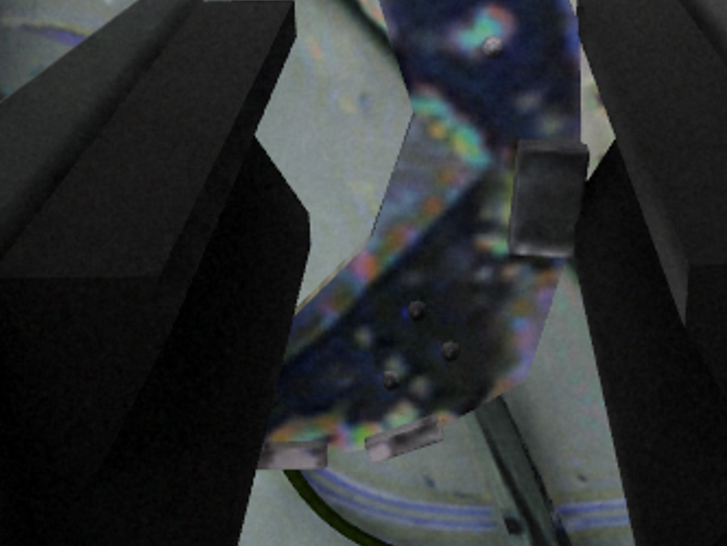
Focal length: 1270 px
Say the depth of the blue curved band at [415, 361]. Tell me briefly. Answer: Estimated at 11.5 cm.
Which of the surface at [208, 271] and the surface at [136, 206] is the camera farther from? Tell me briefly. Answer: The surface at [208, 271].
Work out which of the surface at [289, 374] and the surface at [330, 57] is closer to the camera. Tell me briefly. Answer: Going with the surface at [289, 374].
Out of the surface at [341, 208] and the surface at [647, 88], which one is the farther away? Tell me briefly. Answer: The farther one is the surface at [341, 208].
